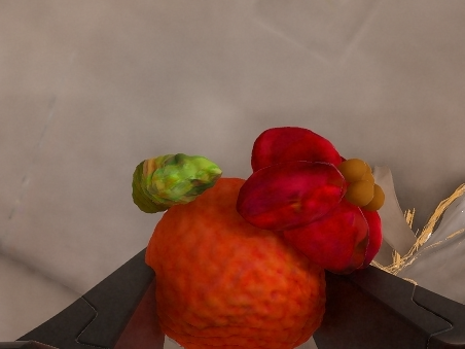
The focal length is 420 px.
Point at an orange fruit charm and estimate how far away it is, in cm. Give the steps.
Position in the image: (209, 269)
Edge pixels: (151, 267), (379, 217)
Apparent size = sqrt((379 - 151)^2 + (267 - 217)^2) = 233 px
True size ≈ 4.6 cm
Depth = focal length * true size / apparent size = 420 * 4.6 / 233 = 8.3 cm
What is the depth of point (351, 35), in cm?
13.8
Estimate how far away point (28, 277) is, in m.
0.172
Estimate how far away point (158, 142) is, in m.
0.154
